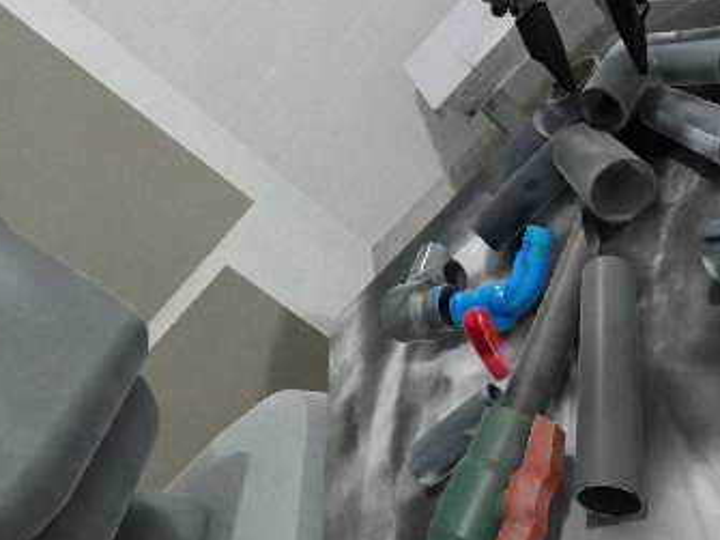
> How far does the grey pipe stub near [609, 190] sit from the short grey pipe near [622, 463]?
Approximately 207 mm
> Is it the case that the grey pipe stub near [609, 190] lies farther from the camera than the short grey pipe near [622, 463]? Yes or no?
Yes
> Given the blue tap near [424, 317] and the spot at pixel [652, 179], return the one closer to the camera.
The spot at pixel [652, 179]
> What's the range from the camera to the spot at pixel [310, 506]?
Approximately 499 mm
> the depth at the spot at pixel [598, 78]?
Approximately 345 mm
